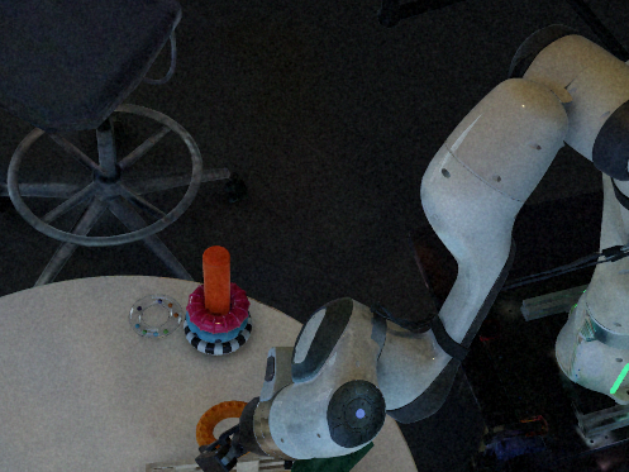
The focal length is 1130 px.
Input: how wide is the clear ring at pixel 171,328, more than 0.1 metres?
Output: Nope
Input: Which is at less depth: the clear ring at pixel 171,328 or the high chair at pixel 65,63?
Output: clear ring
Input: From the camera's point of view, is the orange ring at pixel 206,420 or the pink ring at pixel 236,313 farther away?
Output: pink ring
